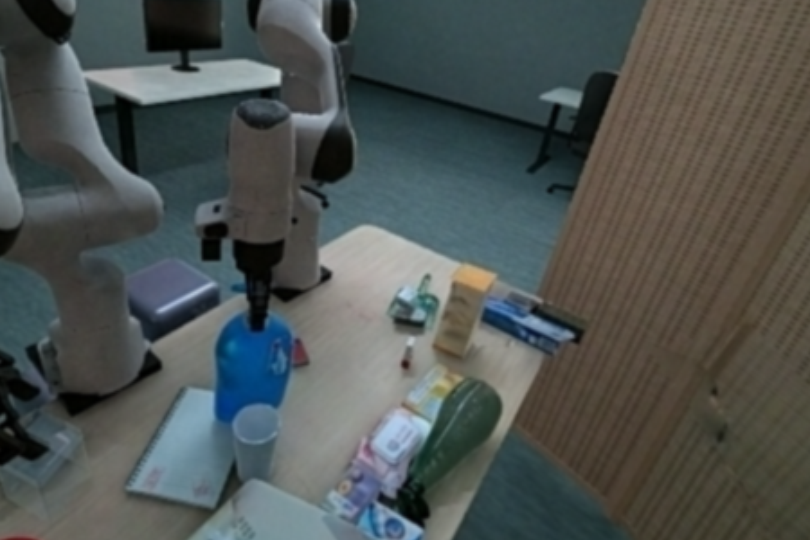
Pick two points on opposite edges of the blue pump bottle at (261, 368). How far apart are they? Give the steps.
Physical size ≈ 12.7 cm
Edges: (216, 367), (291, 369)
Size in the image = sqrt((291 - 216)^2 + (369 - 367)^2) = 75 px
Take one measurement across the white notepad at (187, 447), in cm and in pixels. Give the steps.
Physical size ≈ 15.0 cm
Edges: (155, 435), (232, 466)
Size in the image = sqrt((232 - 155)^2 + (466 - 435)^2) = 83 px
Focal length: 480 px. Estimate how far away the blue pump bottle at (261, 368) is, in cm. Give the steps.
Distance from the camera = focal length * physical size / size in the image = 480 * 12.7 / 75 = 81.3 cm
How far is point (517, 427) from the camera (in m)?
1.830
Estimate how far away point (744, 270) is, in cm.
123.1
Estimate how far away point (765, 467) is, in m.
1.170
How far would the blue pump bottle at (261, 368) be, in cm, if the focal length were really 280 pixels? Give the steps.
Distance from the camera = focal length * physical size / size in the image = 280 * 12.7 / 75 = 47.4 cm
